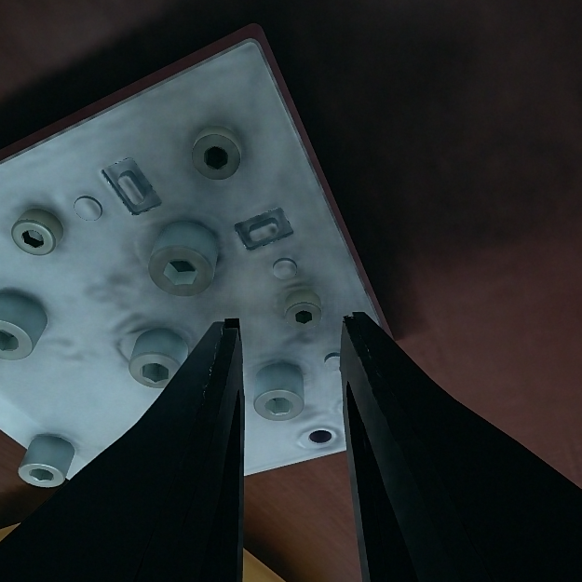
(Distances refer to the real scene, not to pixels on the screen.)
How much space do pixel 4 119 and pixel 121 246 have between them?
5.1cm

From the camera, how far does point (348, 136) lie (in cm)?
12.2

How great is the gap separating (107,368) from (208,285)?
4.5cm

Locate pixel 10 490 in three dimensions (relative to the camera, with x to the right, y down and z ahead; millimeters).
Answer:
(-129, 91, 226)

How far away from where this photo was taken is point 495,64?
0.11 meters

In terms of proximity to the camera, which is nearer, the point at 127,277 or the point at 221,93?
the point at 221,93

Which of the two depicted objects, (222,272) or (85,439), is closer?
(222,272)

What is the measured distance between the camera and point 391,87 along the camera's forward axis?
0.377 ft

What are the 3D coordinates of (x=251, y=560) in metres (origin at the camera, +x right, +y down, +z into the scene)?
(-0.020, 0.138, 0.252)

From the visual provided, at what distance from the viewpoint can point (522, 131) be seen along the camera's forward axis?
0.12 m

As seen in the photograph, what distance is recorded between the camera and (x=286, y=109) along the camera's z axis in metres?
0.08

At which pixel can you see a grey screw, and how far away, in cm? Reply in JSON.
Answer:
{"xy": [30, 237], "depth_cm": 9.5}

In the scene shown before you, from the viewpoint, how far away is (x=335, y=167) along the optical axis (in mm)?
127

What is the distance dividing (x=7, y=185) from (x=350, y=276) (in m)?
0.07

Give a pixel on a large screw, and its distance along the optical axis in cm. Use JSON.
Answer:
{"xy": [283, 382], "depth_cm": 11.7}

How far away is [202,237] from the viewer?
0.309ft

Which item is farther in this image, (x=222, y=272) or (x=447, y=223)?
(x=447, y=223)

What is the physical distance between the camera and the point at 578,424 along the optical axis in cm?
19.9

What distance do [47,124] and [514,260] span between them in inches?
5.23
